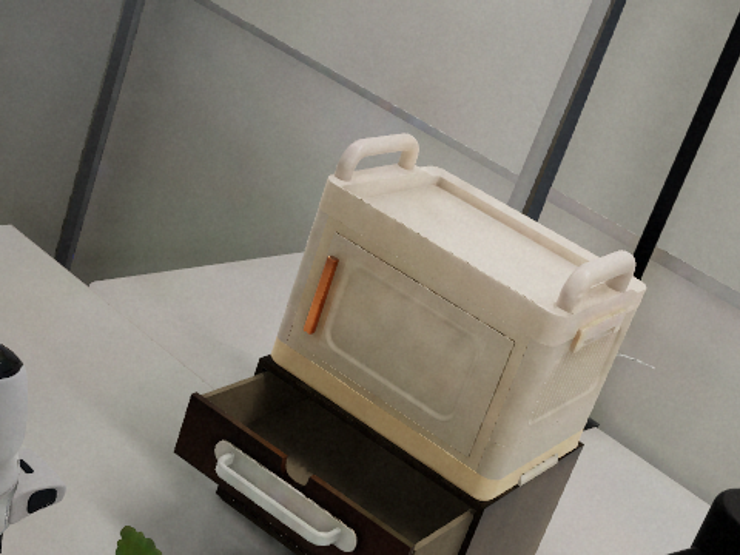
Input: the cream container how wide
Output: 0.40m
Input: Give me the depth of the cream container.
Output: 1.45m
